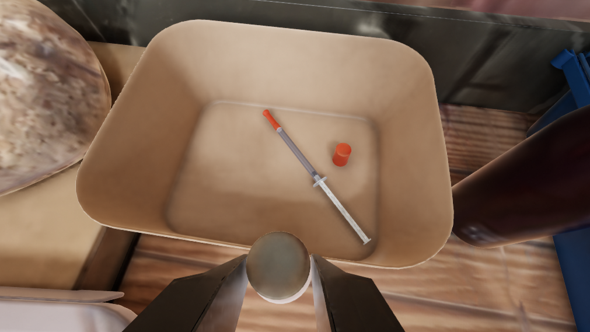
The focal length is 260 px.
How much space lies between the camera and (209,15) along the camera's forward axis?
26.6cm

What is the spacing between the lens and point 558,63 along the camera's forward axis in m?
0.250

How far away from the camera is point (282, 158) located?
0.951 ft

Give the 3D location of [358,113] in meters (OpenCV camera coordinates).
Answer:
(0.077, -0.064, 0.309)

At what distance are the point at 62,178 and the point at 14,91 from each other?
0.087 m

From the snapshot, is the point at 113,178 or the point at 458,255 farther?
the point at 458,255

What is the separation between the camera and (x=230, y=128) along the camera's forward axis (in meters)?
0.307

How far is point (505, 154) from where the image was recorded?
0.628ft

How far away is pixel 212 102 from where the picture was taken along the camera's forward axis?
32.1 centimetres

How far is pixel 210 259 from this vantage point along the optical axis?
0.804 feet

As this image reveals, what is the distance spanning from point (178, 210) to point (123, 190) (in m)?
0.063

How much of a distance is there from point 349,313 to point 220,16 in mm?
298

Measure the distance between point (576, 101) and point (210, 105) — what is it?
1.215 feet

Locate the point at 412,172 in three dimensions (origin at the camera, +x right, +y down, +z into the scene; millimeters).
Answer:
(100, 5, 217)

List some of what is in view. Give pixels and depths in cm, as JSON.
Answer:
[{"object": "orange plunger cap", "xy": [344, 151], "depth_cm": 26.4}, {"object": "small vial", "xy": [266, 261], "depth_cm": 7.8}, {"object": "syringe", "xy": [296, 153], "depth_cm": 28.0}]

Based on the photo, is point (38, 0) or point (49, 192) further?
point (38, 0)

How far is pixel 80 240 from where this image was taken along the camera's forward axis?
0.210 meters

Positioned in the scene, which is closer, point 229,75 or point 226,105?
point 229,75
